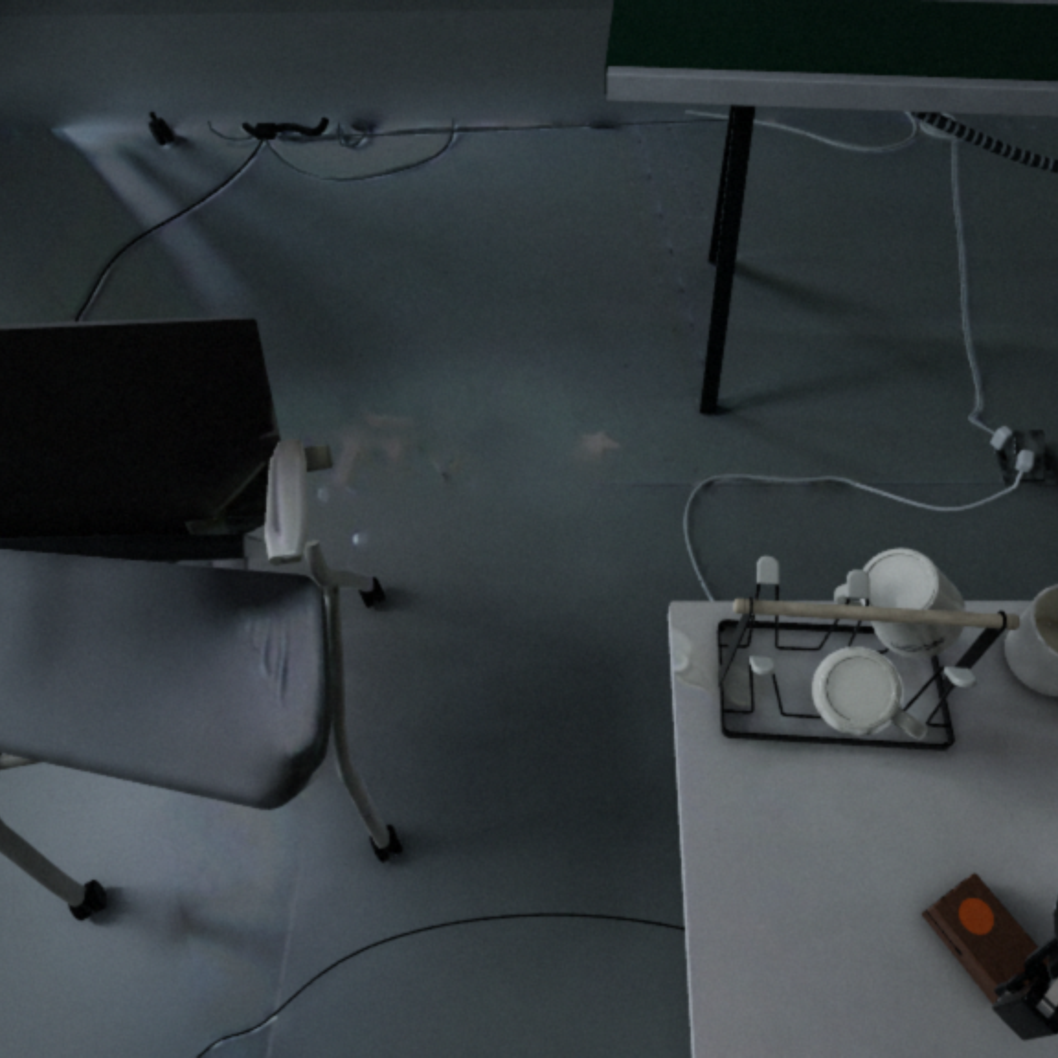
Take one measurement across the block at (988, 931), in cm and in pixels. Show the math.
Physical size ≈ 5.8 cm
Endpoints: (956, 958), (1011, 914)
Size in the image = √((1011 − 956)² + (958 − 914)²) = 70 px
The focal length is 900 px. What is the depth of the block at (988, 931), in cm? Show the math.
Distance from the camera = focal length × physical size ÷ size in the image = 900 × 5.8 ÷ 70 = 74.6 cm
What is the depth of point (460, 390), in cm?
211.2
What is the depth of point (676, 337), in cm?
219.7
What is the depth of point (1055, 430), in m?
2.02
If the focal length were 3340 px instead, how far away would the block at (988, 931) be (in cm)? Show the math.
Distance from the camera = focal length × physical size ÷ size in the image = 3340 × 5.8 ÷ 70 = 276.7 cm
